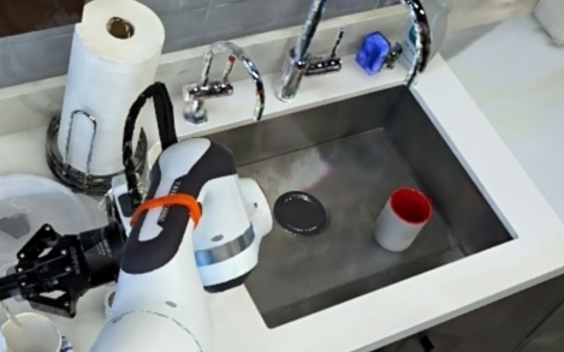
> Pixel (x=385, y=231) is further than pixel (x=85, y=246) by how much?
Pixel (x=385, y=231) is farther by 2.5 ft.
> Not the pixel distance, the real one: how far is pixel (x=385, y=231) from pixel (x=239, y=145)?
approx 1.1 ft
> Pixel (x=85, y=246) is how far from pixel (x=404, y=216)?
Looks like 3.2 ft.
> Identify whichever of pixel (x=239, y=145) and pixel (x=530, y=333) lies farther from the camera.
Pixel (x=530, y=333) is farther.
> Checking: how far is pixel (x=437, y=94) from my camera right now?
About 6.8 ft from the camera.
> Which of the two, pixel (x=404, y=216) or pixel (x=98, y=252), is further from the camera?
I think pixel (x=404, y=216).
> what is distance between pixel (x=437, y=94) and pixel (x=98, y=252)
They're about 3.5 ft apart.
